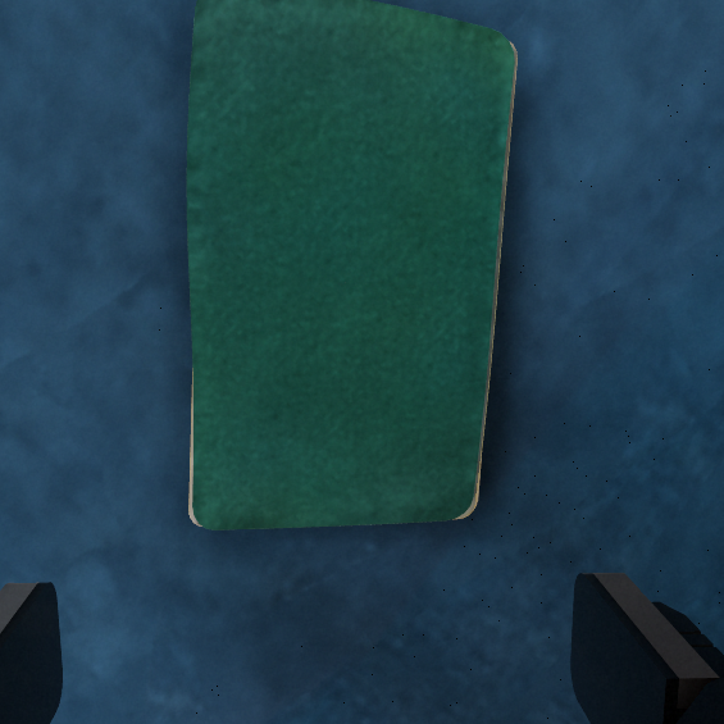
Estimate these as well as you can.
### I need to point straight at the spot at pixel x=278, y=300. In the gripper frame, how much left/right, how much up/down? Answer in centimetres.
left by 0.8, up by 5.0

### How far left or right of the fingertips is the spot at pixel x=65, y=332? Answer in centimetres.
left by 6.3

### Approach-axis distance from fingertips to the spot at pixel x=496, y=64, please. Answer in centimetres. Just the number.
5.3

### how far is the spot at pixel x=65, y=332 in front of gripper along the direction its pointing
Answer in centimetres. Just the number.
8.4

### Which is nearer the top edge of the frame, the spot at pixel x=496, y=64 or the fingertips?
the spot at pixel x=496, y=64

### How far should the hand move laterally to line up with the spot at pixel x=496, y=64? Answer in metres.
right by 0.038

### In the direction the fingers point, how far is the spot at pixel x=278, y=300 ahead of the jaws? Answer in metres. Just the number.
0.053

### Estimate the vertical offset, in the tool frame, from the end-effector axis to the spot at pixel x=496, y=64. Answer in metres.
up by 0.099

